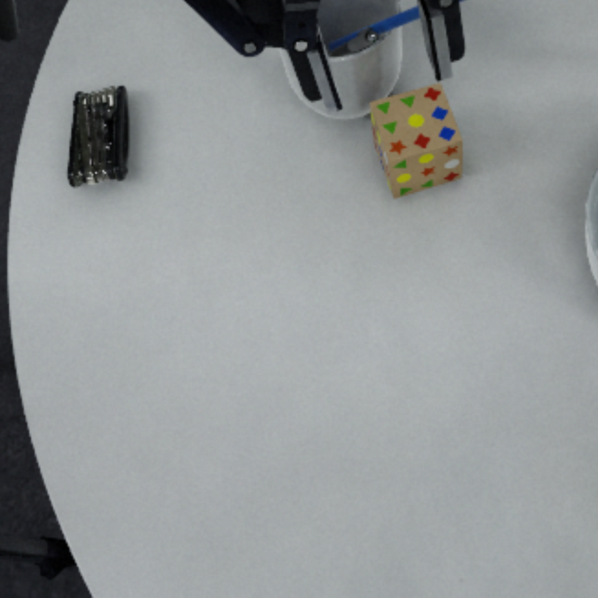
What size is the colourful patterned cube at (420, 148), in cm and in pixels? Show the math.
Actual span ≈ 7.3 cm
Endpoints: (402, 93), (433, 186)
Span in pixels = √((433 − 402)² + (186 − 93)²) = 98 px
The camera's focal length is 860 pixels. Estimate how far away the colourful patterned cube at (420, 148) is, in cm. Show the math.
Distance = focal length × actual span / span in pixels = 860 × 7.3 / 98 = 64.1 cm
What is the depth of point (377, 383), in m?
0.593
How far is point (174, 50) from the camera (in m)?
0.737
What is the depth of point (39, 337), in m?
0.645
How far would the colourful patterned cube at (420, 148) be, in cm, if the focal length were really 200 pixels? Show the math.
Distance = focal length × actual span / span in pixels = 200 × 7.3 / 98 = 14.9 cm
